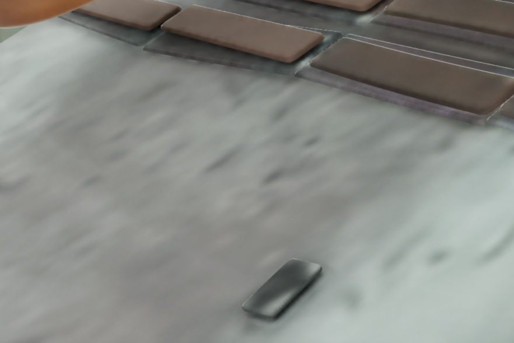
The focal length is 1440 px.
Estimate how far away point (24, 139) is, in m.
0.37
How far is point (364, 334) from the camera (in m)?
0.25
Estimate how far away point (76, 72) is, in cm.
39.9
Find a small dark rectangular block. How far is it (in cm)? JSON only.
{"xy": [293, 270], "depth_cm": 26.7}
